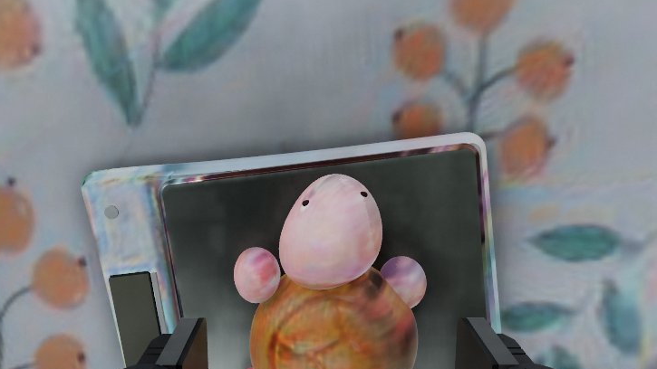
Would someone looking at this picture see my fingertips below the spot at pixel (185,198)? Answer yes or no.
Yes.
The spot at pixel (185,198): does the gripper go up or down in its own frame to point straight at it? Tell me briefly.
Move up.
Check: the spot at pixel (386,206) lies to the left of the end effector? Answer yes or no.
no
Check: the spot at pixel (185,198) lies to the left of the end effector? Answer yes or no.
yes
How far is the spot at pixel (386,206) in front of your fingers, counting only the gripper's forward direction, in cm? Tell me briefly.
1.3 cm more.
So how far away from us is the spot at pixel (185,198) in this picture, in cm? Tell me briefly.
About 20.5 cm.
